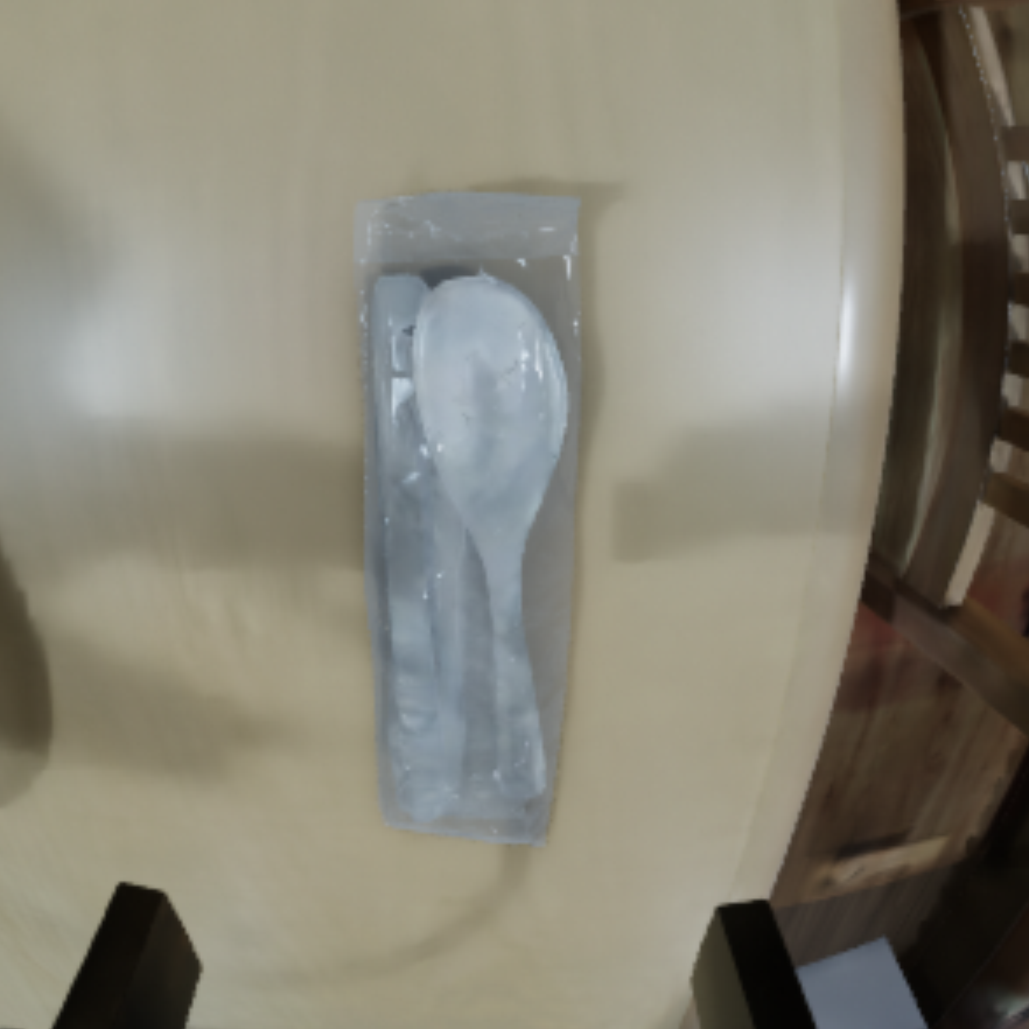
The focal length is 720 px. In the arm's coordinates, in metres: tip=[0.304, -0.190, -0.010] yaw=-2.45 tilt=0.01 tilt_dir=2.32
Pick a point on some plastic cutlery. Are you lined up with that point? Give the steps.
Plastic cutlery: at (449, 624)
Spot straight below the gripper: (461, 608)
Error right in the picture ≈ -0.003 m
Error up in the picture ≈ -0.005 m
Picture right, in the arm's axes = (cos(yaw), sin(yaw)) = (cos(-2.45), sin(-2.45)) = (-0.770, -0.638)
Picture up, in the arm's axes = (-sin(yaw), cos(yaw)) = (0.638, -0.770)
Move = error right × picture right + error up × picture up = -0.003 × (-0.770, -0.638) + (-0.005) × (0.638, -0.770) = (-0.001, 0.006) m
Target = tip + move = (0.304, -0.190) + (-0.001, 0.006) = (0.303, -0.184) m
Length of the move = √((-0.001)² + 0.006²) = 0.006 m
Lined up (within 0.02 m)? 0.006 < 0.02, so yes
